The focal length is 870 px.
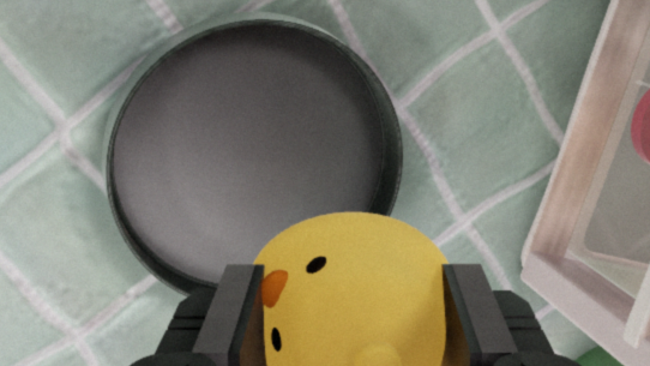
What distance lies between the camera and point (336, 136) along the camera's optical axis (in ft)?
0.833

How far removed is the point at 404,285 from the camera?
5.59 inches

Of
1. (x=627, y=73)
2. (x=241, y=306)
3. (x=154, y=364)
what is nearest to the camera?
(x=154, y=364)

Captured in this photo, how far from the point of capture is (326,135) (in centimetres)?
25.3

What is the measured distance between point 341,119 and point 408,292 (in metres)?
0.117

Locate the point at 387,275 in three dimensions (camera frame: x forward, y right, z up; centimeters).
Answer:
(14.2, 1.0, -1.5)

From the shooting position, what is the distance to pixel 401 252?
14.8cm

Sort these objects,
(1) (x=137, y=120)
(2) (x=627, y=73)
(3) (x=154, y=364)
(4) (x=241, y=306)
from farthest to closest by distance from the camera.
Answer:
1. (2) (x=627, y=73)
2. (1) (x=137, y=120)
3. (4) (x=241, y=306)
4. (3) (x=154, y=364)

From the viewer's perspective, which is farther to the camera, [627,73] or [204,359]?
[627,73]

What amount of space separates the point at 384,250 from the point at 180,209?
4.45 inches

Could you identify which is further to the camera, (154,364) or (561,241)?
(561,241)

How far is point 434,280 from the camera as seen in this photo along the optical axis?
5.88 inches

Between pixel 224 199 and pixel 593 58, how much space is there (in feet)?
0.397

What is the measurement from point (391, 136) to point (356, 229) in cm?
10.6

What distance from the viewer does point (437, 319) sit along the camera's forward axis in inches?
5.68

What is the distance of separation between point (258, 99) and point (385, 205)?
4.8cm

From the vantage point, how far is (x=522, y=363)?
4.37 inches

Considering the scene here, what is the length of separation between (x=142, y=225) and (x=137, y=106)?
0.034m

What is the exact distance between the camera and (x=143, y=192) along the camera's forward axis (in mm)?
243

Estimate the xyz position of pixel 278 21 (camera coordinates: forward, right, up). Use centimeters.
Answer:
(22.8, -1.2, 4.2)

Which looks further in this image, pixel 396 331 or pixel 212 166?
pixel 212 166

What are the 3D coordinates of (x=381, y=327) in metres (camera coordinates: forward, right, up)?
(0.139, 0.009, -0.023)

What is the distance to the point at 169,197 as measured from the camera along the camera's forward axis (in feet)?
0.807
